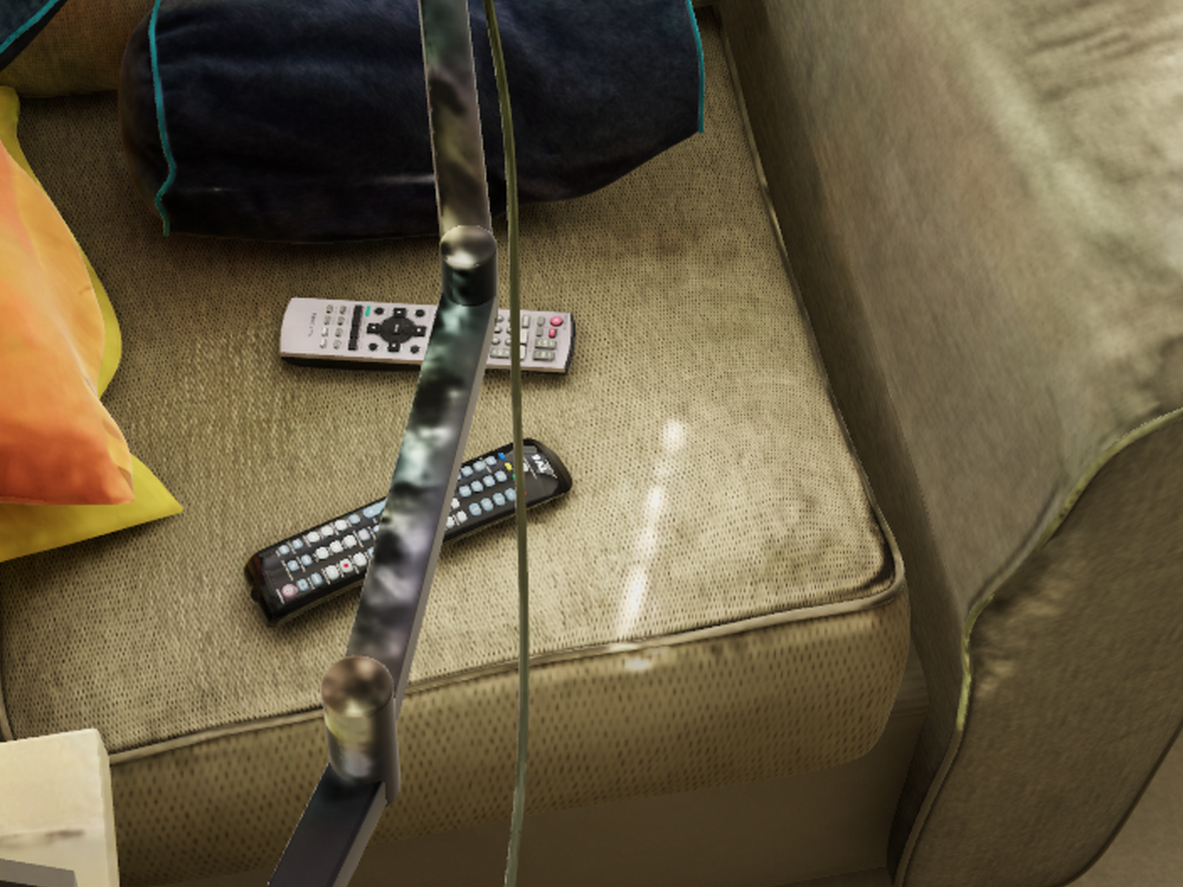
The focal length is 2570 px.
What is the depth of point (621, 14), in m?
1.71
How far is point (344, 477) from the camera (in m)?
1.66
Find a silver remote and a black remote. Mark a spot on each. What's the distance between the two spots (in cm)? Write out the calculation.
Silver remote: at (396, 329), depth ≈ 171.4 cm
Black remote: at (332, 559), depth ≈ 159.3 cm
Offset in the image plane ≈ 14.8 cm
Depth offset = 171.4 - 159.3 = 12.1 cm
Straight-line distance = √(offset in the image plane² + depth offset²) = √(14.8² + 12.1²) = 19.1 cm
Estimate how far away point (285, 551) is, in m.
1.59
